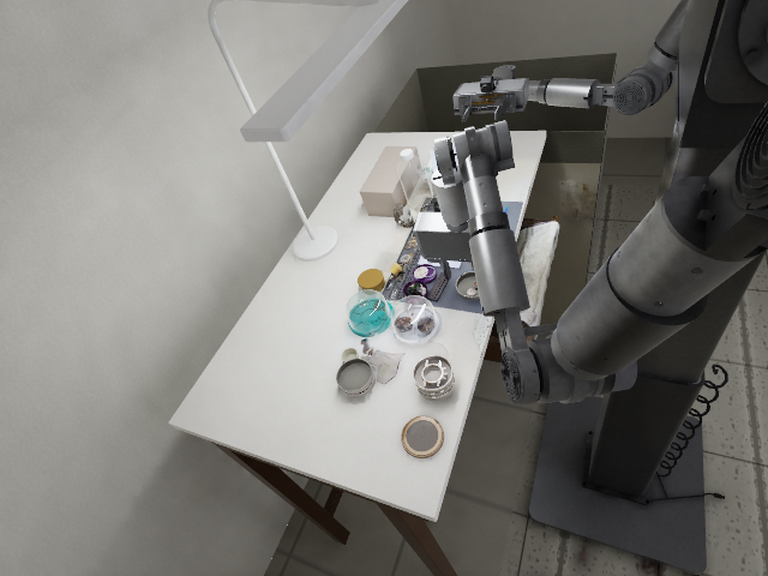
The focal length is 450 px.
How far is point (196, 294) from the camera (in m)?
1.14
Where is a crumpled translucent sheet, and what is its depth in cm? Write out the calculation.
Location: (385, 375)
Endpoints: (376, 369), (403, 352)
Span in pixels = √((403 - 376)² + (369 - 352)²) = 32 px
True span ≈ 5.9 cm
Depth = focal length × true span / span in pixels = 450 × 5.9 / 32 = 83.0 cm
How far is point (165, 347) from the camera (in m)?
1.07
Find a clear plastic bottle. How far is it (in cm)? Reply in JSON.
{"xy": [415, 183], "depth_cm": 107.2}
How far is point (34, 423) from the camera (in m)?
0.83
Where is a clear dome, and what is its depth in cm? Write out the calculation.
Location: (413, 319)
Endpoints: (406, 296), (420, 339)
Span in pixels = √((420 - 406)² + (339 - 296)²) = 45 px
True span ≈ 8.8 cm
Depth = focal length × true span / span in pixels = 450 × 8.8 / 45 = 88.0 cm
